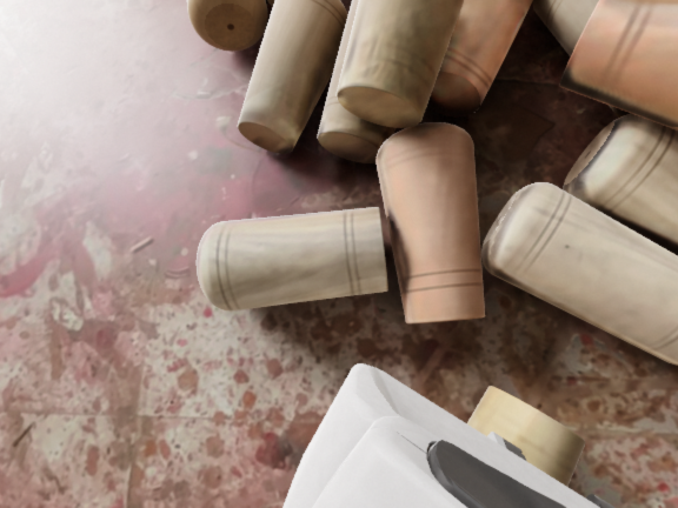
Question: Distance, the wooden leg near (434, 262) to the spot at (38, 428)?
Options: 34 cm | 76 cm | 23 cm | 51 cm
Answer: 34 cm

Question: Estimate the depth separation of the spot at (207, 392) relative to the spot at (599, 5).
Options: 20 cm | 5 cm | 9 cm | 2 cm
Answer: 9 cm

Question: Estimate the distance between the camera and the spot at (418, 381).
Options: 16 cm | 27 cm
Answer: 27 cm

